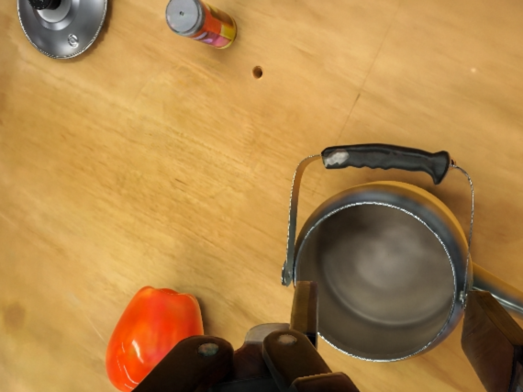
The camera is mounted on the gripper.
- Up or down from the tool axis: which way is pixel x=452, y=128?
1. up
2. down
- 1
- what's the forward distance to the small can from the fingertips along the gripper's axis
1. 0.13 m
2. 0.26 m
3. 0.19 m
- 3
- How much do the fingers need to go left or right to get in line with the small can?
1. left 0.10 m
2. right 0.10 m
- 1
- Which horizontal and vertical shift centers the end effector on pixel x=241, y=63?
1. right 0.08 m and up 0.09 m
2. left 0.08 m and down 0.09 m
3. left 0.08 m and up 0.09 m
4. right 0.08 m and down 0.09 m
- 3
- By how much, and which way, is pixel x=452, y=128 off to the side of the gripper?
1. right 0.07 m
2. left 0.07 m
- 1
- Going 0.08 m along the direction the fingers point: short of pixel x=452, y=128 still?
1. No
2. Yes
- 2
